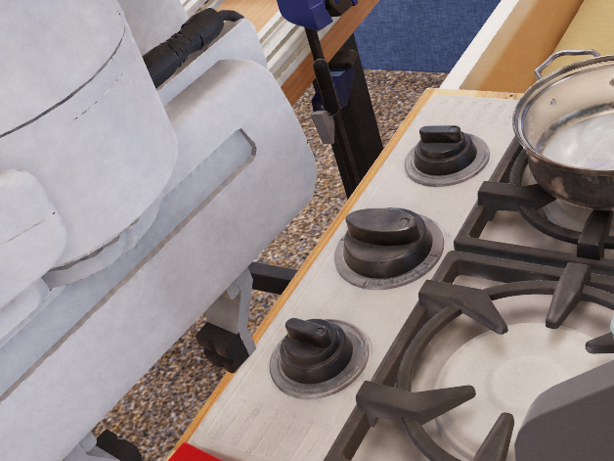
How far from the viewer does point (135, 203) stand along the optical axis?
0.279 metres

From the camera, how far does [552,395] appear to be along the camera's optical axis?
9.15 inches

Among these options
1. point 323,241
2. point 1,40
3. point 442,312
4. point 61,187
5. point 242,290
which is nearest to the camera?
point 1,40

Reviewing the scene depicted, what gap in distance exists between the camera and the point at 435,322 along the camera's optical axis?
1.408ft

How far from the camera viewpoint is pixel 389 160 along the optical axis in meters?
0.558

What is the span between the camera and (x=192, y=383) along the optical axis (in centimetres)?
123.1

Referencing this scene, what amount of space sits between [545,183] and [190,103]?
0.206 m

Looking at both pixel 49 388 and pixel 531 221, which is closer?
pixel 49 388

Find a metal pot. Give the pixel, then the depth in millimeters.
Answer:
(592, 145), 487 millimeters

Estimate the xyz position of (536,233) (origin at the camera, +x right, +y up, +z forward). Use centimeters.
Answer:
(11.6, -0.2, 47.8)

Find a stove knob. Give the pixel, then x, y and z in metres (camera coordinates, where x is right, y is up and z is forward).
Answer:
[320,362], at (0.006, -0.061, 0.433)

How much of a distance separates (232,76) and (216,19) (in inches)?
0.88

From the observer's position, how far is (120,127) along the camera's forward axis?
268 millimetres

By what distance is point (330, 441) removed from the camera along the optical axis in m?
0.410

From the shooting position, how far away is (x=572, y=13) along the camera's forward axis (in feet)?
2.698

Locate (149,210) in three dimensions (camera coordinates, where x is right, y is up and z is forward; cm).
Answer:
(-5.1, 0.6, 30.4)

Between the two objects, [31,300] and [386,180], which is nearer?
[31,300]

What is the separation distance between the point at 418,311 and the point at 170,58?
0.182 meters

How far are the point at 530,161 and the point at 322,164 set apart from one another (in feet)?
3.511
